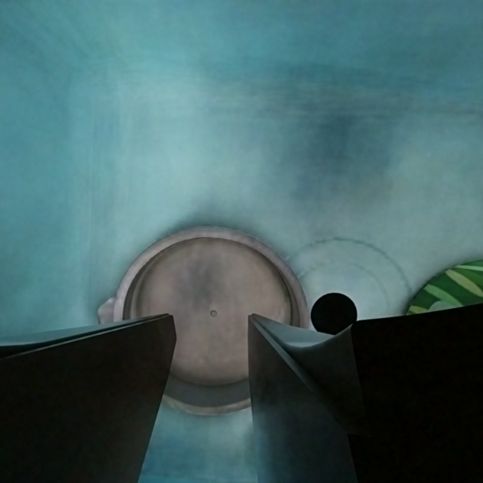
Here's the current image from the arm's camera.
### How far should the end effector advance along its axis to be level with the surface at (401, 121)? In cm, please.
4.2 cm

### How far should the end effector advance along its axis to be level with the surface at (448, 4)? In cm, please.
2.0 cm

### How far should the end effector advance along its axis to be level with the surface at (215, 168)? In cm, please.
3.6 cm

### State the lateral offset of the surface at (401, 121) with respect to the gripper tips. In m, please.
right 0.065 m

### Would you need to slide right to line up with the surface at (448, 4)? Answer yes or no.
yes

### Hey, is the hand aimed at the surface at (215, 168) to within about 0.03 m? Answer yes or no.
no

